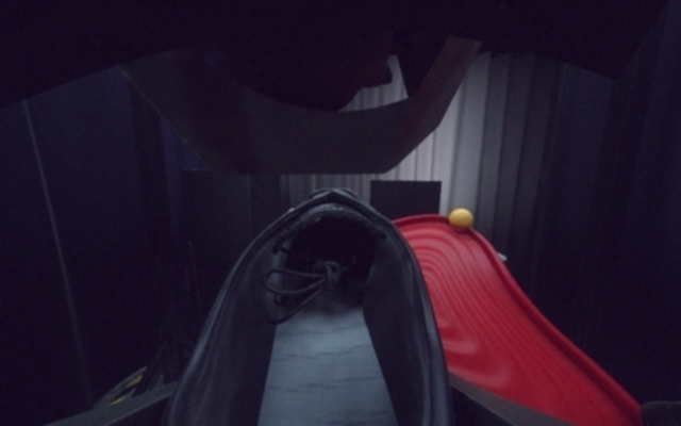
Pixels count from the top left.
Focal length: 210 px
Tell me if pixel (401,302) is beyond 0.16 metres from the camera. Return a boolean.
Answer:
false
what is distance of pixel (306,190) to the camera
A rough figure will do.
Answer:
2.04 metres
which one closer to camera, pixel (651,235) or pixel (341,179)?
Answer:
pixel (651,235)
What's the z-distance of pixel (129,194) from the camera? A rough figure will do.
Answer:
1.18 metres
